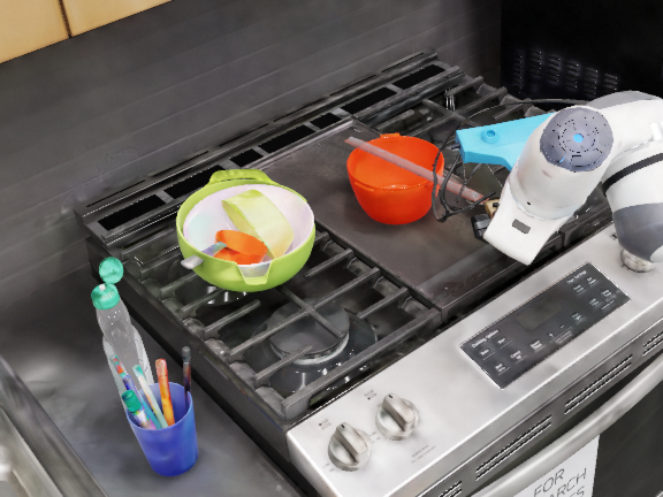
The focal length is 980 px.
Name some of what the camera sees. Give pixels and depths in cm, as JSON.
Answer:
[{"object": "pen", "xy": [139, 374], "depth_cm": 120.2}, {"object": "green bowl", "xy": [231, 276], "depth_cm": 125.1}, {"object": "stove grate", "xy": [238, 366], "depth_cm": 123.3}, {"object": "blue cup", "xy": [177, 442], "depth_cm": 117.6}]

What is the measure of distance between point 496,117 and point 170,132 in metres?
0.536

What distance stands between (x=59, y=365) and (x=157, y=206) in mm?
289

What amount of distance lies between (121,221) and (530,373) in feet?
2.177

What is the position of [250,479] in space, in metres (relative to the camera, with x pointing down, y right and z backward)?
(0.283, -0.100, -1.203)

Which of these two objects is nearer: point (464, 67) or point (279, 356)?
point (279, 356)

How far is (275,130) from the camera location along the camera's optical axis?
165.3cm

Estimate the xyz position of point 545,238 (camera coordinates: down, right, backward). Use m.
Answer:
(-0.011, 0.241, -1.104)

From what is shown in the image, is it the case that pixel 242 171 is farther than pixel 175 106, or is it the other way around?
pixel 175 106

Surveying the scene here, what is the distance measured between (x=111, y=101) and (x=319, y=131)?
1.161 ft

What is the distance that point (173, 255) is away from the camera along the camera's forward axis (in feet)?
4.604

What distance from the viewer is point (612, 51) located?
1.617m

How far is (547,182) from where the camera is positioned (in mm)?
1009

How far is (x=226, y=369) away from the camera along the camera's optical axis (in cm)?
124.0

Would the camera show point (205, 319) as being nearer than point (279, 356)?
No

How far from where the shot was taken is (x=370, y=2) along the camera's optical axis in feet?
5.594

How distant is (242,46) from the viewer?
1580mm

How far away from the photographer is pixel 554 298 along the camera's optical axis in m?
1.308
